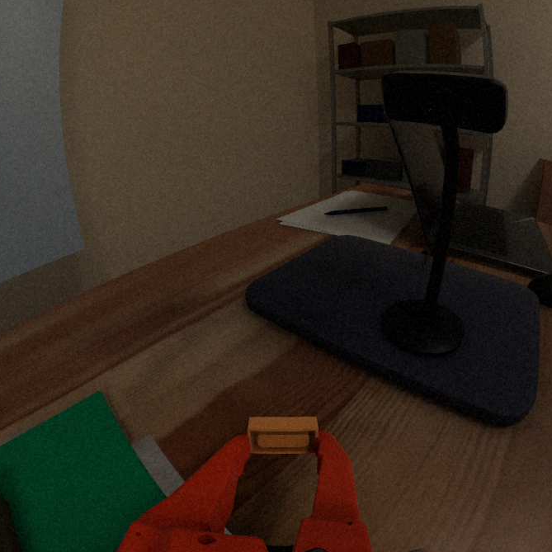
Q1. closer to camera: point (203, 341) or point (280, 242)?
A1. point (203, 341)

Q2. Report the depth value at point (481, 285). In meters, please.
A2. approximately 0.278 meters

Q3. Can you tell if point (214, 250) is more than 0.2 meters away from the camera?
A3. yes

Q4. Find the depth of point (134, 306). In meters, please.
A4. approximately 0.327 meters

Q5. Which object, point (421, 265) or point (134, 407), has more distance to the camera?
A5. point (421, 265)

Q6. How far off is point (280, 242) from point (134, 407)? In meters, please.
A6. approximately 0.328 meters

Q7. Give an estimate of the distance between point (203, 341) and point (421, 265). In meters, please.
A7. approximately 0.268 meters

